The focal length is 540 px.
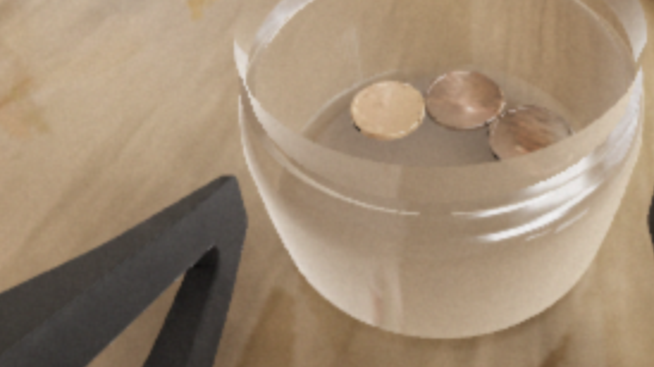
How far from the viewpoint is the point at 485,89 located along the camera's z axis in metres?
0.153

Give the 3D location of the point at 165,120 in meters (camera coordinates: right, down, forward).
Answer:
(-0.047, -0.021, 0.176)

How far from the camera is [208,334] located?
0.112 meters

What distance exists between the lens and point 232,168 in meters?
0.160

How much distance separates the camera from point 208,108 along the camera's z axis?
176mm

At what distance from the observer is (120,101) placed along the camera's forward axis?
0.606 feet

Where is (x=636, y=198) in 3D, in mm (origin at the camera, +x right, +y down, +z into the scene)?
(80, 4, 130)

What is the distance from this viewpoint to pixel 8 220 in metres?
0.163

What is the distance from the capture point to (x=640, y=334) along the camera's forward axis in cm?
11.2

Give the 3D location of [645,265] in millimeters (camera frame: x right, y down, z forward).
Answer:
(75, 19, 120)

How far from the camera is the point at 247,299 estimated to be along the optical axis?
136mm

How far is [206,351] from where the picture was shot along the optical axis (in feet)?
0.366
